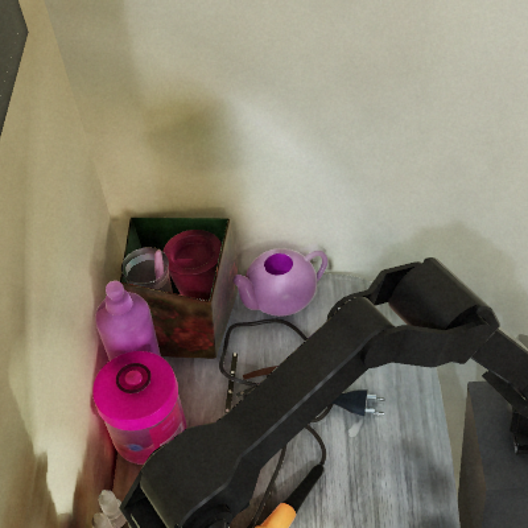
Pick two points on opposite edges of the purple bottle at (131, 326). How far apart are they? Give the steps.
True size ≈ 6.0 cm
Endpoints: (100, 334), (152, 322)
Size in pixels = √((152 − 100)² + (334 − 322)²) = 53 px
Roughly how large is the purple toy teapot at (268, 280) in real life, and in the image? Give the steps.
True size ≈ 10.3 cm
Endpoints: (233, 278), (316, 284)
Size in pixels = √((316 − 233)² + (284 − 278)²) = 83 px
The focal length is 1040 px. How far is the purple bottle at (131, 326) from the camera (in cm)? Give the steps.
Distance = focal length × true size ÷ size in pixels = 1040 × 6.0 ÷ 53 = 117.7 cm
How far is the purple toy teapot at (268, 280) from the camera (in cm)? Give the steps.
Distance = focal length × true size ÷ size in pixels = 1040 × 10.3 ÷ 83 = 129.1 cm
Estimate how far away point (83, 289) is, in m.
1.132
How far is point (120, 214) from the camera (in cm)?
127.6
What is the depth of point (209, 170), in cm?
121.8
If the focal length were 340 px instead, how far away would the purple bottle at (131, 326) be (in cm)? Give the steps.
Distance = focal length × true size ÷ size in pixels = 340 × 6.0 ÷ 53 = 38.5 cm
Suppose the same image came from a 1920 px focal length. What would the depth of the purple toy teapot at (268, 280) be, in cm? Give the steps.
Distance = focal length × true size ÷ size in pixels = 1920 × 10.3 ÷ 83 = 238.3 cm
